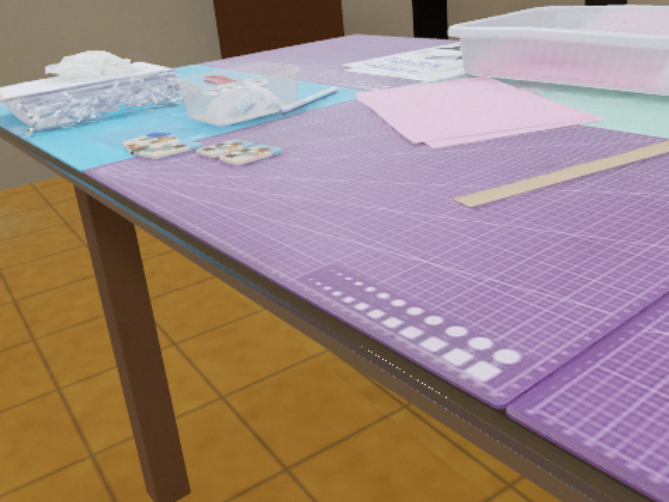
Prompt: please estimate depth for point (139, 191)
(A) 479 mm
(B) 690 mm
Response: (B)

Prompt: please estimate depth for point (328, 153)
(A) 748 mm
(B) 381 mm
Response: (A)

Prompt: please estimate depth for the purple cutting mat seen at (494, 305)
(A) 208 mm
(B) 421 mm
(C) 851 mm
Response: (B)

